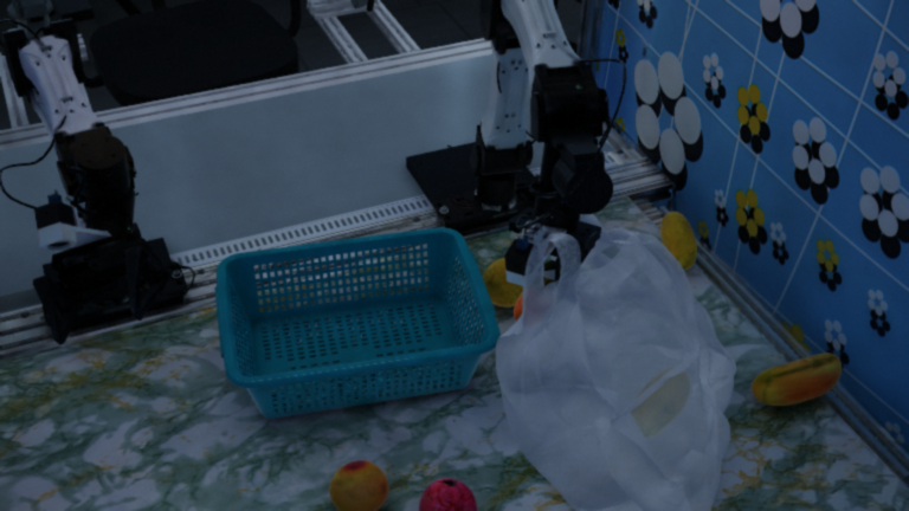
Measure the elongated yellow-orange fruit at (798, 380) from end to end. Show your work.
True span ≈ 12.4 cm
Edges: (754, 394), (841, 368)
Apparent span = √((841 − 754)² + (394 − 368)²) = 91 px
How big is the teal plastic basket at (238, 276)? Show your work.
True span ≈ 35.8 cm
Edges: (220, 341), (491, 299)
Apparent span = √((491 − 220)² + (341 − 299)²) = 274 px
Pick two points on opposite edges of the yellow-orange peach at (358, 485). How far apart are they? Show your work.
True span ≈ 7.0 cm
Edges: (330, 485), (389, 485)
Apparent span = 389 − 330 = 59 px
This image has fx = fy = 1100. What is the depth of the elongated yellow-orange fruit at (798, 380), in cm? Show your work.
Distance from the camera = focal length × true span ÷ apparent span = 1100 × 12.4 ÷ 91 = 149.9 cm
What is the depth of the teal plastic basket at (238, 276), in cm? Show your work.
Distance from the camera = focal length × true span ÷ apparent span = 1100 × 35.8 ÷ 274 = 143.7 cm
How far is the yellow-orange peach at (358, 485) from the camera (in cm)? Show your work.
Distance from the camera = focal length × true span ÷ apparent span = 1100 × 7.0 ÷ 59 = 130.5 cm
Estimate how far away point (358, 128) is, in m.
1.990
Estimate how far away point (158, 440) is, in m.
1.408
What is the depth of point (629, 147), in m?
1.967
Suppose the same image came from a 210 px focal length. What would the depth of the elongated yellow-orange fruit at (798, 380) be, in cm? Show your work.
Distance from the camera = focal length × true span ÷ apparent span = 210 × 12.4 ÷ 91 = 28.6 cm
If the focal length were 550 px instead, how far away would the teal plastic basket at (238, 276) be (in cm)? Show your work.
Distance from the camera = focal length × true span ÷ apparent span = 550 × 35.8 ÷ 274 = 71.9 cm
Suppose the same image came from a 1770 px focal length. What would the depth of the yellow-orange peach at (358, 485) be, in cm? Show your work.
Distance from the camera = focal length × true span ÷ apparent span = 1770 × 7.0 ÷ 59 = 210.0 cm
